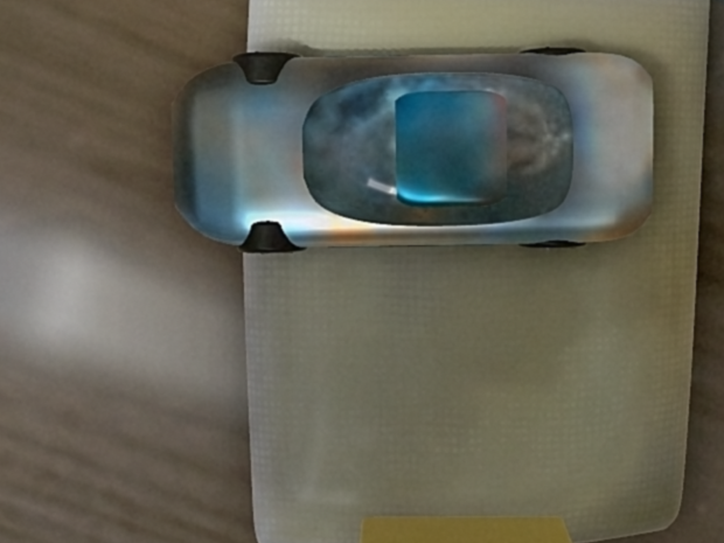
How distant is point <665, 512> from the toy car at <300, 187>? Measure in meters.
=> ~0.087 m.
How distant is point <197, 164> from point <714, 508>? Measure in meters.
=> ~0.114 m.
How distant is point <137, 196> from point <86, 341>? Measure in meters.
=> ~0.028 m.
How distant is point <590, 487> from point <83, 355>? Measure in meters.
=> ~0.094 m.
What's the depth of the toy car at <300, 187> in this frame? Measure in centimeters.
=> ~17.8 cm.
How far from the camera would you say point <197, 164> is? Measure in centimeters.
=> ~18.1 cm.
